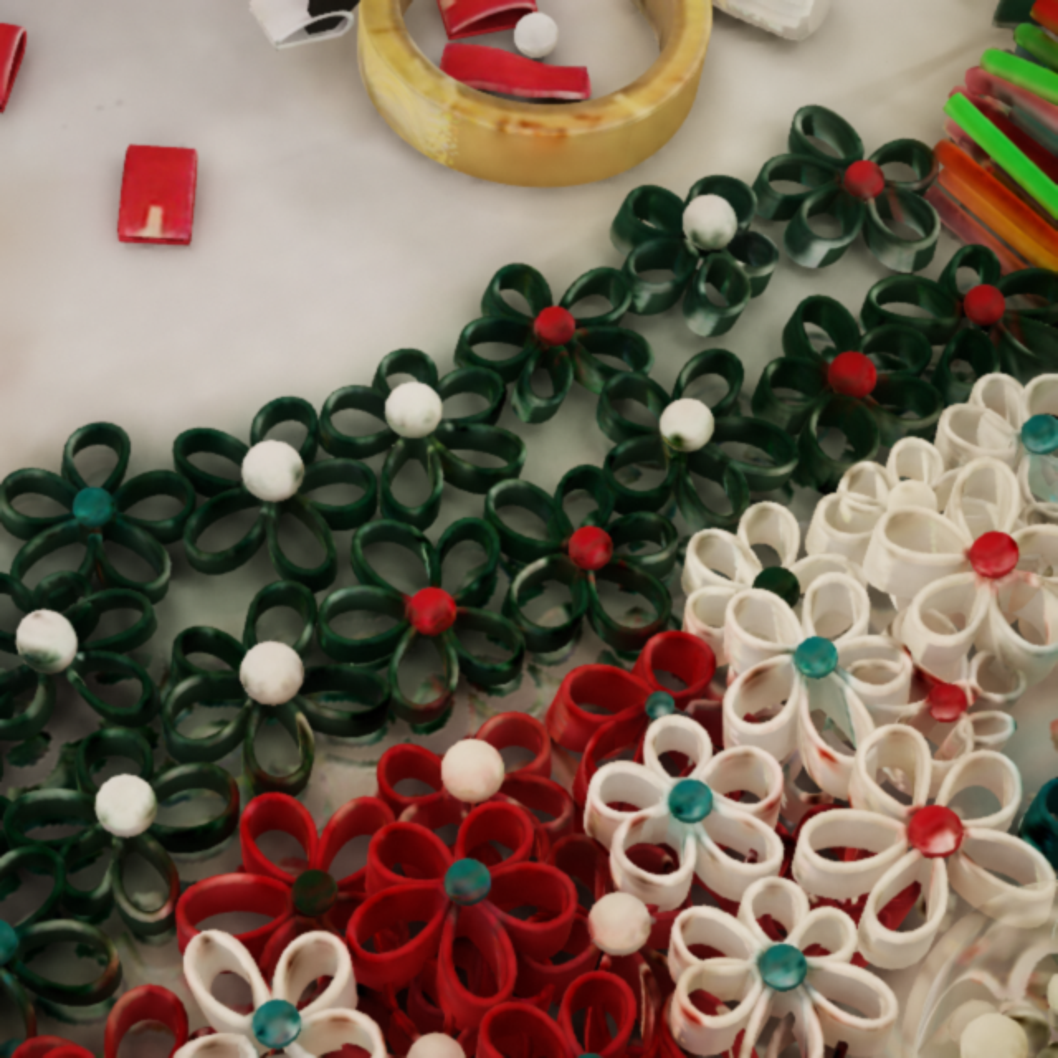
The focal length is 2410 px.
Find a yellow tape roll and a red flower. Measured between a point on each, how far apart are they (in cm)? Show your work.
Yellow tape roll: pixel (630, 126), depth ≈ 61.1 cm
Red flower: pixel (551, 890), depth ≈ 49.7 cm
Gap across the image ≈ 17.8 cm
Depth gap = 61.1 - 49.7 = 11.4 cm
Straight-line distance = √(gap across the image² + depth gap²) = √(17.8² + 11.4²) = 21.1 cm
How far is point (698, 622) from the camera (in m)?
0.538
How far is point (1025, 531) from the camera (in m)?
0.538
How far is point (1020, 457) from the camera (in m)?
0.576
